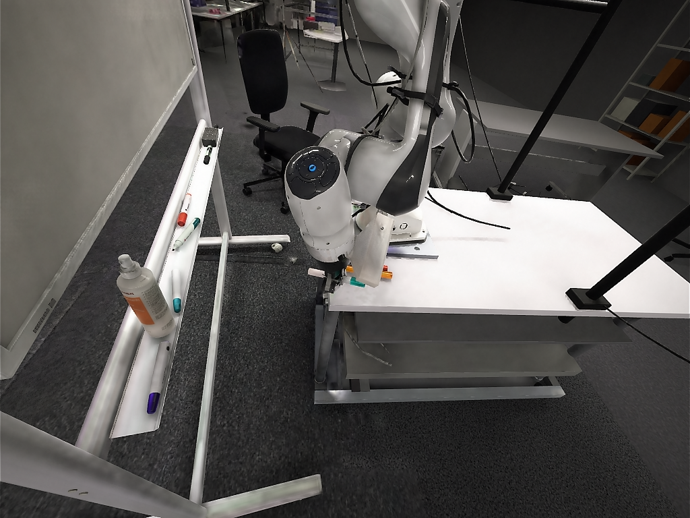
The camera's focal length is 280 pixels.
### Let me know the depth of the black office chair at (251, 48). (Unit: feet) Round it. Write numbers in words.
five feet

### What's the distance to the point at (661, 458) from the camera position? (Unit: feet) Round it. Write numbers in words.
four feet

### Estimate the distance that separates the white spray bottle at (150, 305) and the point at (58, 339). (Unit: feet) Round it. Write numbers in words.
four feet

### More than 0.63 feet between the camera and the white spray bottle at (150, 305)? (Y/N)
Y

### Between the point at (180, 487) and the point at (103, 299), which is nearer the lens?
the point at (180, 487)

### What's the camera's distance to the point at (255, 240)? (Unit: feet) Round it. Write numbers in words.
six feet

### Please tell me the depth of the point at (58, 339) as seen from the camera. (Unit: feet) Round it. Write numbers in words.
four feet

### Depth reading at the point at (94, 302)? (Unit: feet) Round it. Write numbers in words.
five feet

